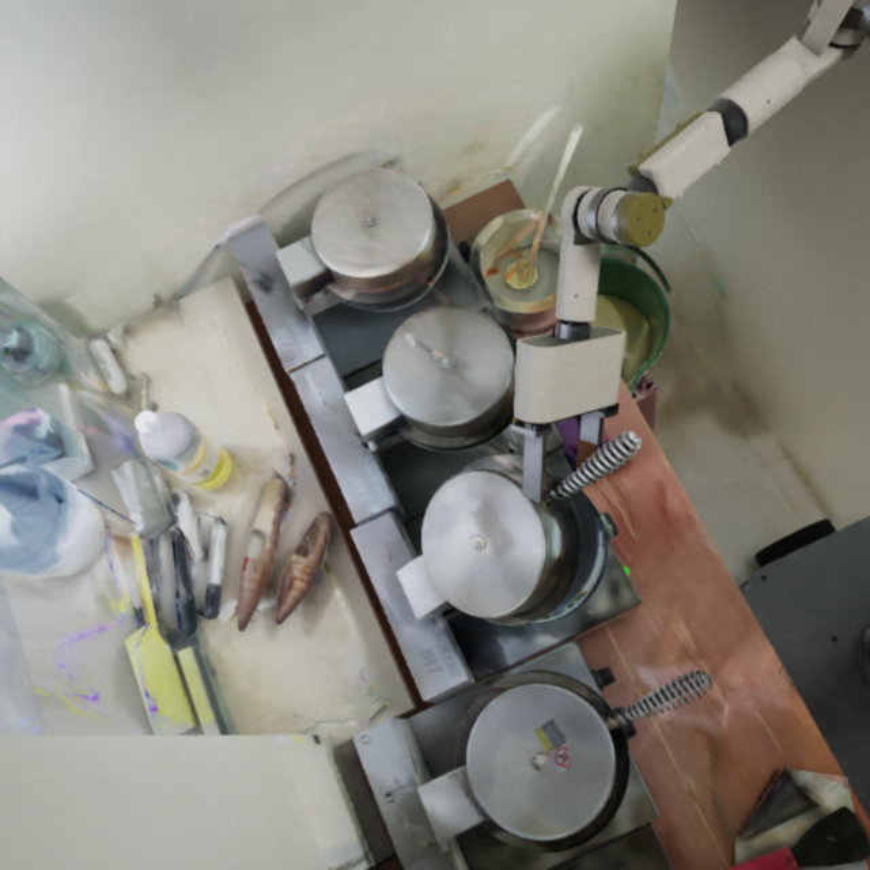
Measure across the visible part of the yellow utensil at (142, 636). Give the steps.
True size ≈ 5.7 cm
Endpoints: (125, 642), (164, 630)
Size in the image = √((164 − 125)² + (642 − 630)²) = 41 px
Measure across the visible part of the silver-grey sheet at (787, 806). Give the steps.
True size ≈ 17.2 cm
Endpoints: (734, 836), (842, 776)
Size in the image = √((842 − 734)² + (836 − 776)²) = 124 px
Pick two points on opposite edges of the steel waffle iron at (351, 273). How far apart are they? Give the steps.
True size ≈ 30.8 cm
Endpoints: (262, 318), (448, 227)
Size in the image = √((448 − 262)² + (318 − 227)²) = 207 px
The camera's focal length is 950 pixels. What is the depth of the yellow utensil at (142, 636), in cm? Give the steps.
Depth = focal length × true size ÷ size in the image = 950 × 5.7 ÷ 41 = 132.1 cm
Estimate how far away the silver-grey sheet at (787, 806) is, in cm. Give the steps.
Depth = focal length × true size ÷ size in the image = 950 × 17.2 ÷ 124 = 131.8 cm
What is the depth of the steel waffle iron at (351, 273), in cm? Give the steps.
Depth = focal length × true size ÷ size in the image = 950 × 30.8 ÷ 207 = 141.4 cm
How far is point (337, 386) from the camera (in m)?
1.372
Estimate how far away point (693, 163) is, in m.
0.973
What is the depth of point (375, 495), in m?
1.316
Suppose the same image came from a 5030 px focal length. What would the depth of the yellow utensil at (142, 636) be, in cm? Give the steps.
Depth = focal length × true size ÷ size in the image = 5030 × 5.7 ÷ 41 = 699.3 cm
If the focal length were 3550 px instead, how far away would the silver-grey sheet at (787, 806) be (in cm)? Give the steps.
Depth = focal length × true size ÷ size in the image = 3550 × 17.2 ÷ 124 = 492.4 cm
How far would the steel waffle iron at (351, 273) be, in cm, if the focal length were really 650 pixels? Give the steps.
Depth = focal length × true size ÷ size in the image = 650 × 30.8 ÷ 207 = 96.7 cm
